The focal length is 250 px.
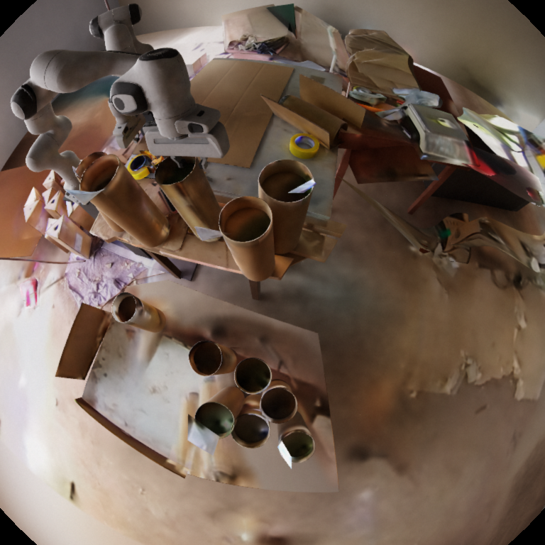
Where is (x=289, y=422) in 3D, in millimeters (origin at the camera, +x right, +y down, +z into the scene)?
(59, 533, 769)

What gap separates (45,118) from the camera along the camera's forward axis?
44.6 centimetres

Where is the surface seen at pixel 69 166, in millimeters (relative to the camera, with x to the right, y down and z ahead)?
(-817, -428, 700)

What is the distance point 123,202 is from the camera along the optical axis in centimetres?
55.2

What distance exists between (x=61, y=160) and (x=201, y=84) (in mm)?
934

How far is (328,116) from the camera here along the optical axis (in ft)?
2.94

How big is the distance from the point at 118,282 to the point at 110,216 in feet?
3.95

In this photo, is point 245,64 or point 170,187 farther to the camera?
point 245,64

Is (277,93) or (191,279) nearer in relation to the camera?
(277,93)

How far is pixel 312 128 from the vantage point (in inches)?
34.78

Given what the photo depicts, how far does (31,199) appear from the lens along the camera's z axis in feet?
4.19

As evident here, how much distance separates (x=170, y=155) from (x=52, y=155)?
24.02 inches

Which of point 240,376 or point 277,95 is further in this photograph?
point 277,95

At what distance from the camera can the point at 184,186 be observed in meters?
0.55

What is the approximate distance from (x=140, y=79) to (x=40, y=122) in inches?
21.84

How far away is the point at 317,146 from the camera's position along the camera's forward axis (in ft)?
3.09

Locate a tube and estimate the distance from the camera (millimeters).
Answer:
(212, 416), 663 millimeters

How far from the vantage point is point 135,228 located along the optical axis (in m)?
0.67
